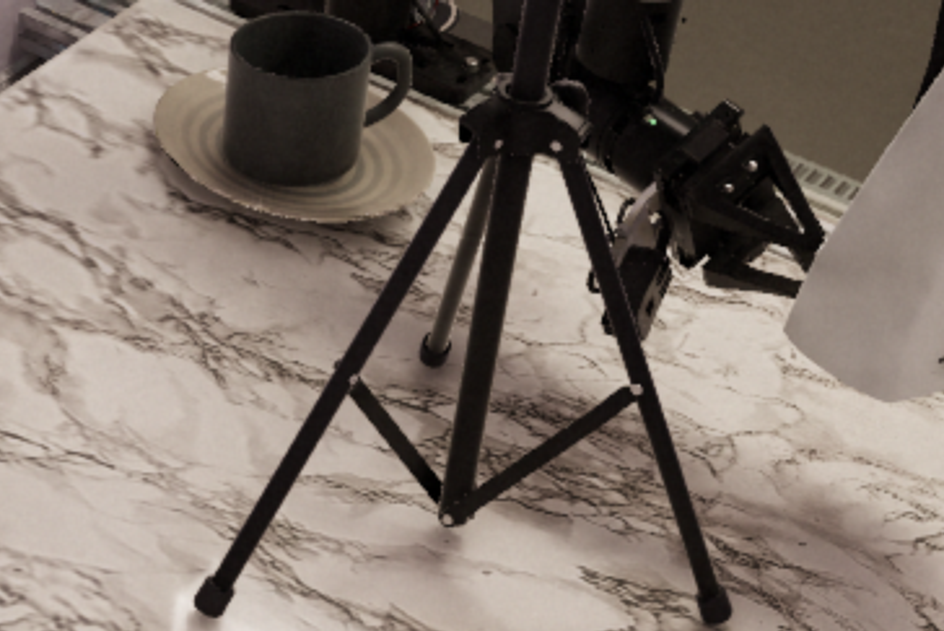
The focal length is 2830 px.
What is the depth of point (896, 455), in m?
1.785
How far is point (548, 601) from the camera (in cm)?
163.4
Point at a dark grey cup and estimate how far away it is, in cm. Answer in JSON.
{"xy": [278, 92], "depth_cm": 185.0}
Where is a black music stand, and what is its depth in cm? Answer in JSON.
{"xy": [540, 112], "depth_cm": 146.7}
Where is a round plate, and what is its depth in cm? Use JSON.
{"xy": [188, 112], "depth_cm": 195.6}
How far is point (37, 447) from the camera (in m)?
1.676
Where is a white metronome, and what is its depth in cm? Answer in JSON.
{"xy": [929, 219], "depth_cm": 158.8}
